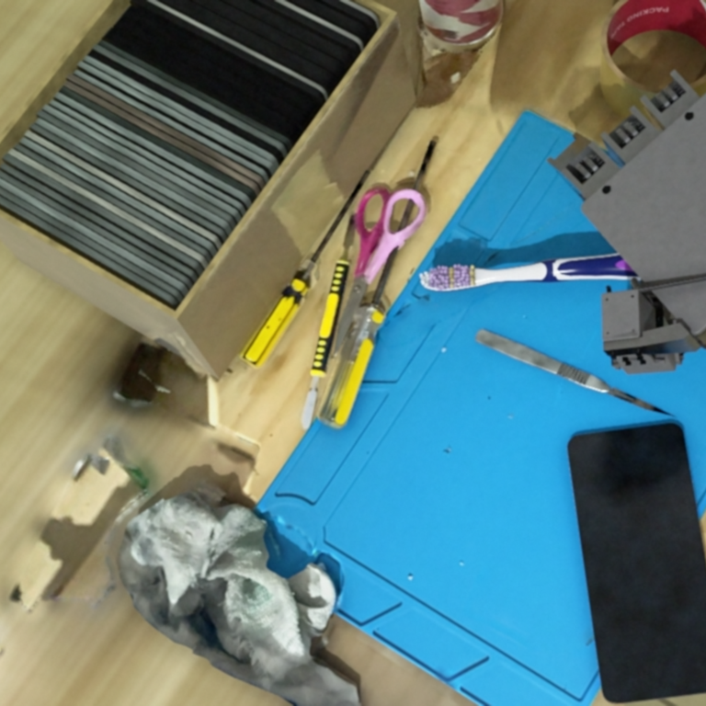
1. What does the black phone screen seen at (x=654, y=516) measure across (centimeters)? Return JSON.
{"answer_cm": 7.1}
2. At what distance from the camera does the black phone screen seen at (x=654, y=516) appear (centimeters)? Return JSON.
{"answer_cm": 84.7}
